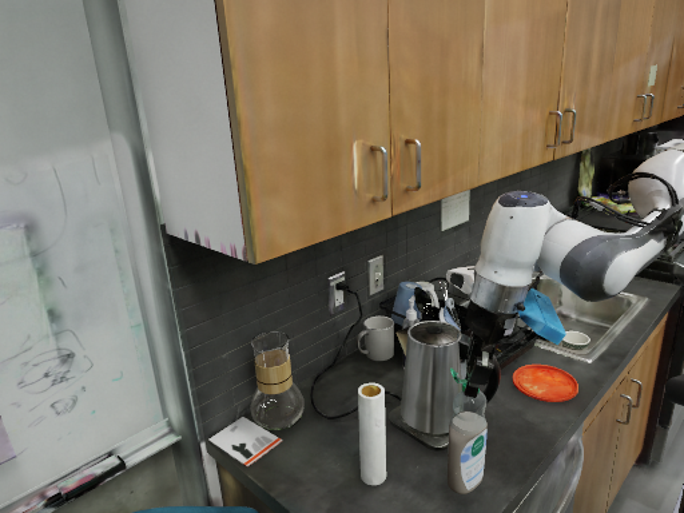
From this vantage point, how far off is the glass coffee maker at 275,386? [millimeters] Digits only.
1146
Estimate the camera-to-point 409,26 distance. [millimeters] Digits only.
934
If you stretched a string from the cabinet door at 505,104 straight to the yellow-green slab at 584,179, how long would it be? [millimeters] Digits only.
1443
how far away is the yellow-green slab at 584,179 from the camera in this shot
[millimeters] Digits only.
2465
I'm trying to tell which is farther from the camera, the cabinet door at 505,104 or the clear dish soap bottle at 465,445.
cabinet door
